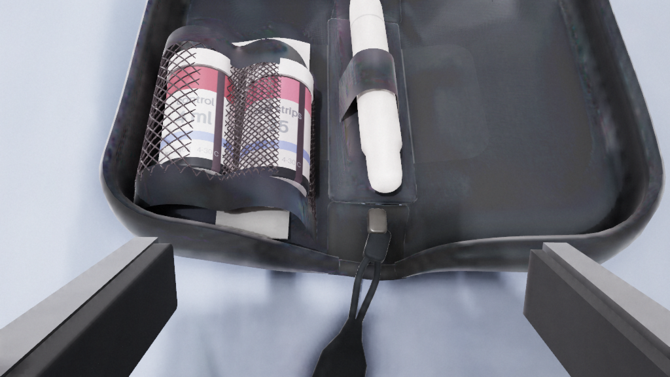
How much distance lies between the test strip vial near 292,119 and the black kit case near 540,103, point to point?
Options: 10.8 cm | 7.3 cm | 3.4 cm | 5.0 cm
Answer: 10.8 cm
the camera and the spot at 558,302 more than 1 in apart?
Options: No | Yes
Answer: Yes
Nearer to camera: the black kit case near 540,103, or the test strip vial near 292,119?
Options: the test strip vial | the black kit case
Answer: the test strip vial
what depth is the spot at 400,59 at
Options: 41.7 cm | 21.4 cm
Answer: 21.4 cm
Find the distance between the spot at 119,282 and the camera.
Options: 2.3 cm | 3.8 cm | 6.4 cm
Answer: 6.4 cm
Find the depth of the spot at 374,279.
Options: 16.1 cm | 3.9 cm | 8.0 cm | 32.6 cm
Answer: 16.1 cm
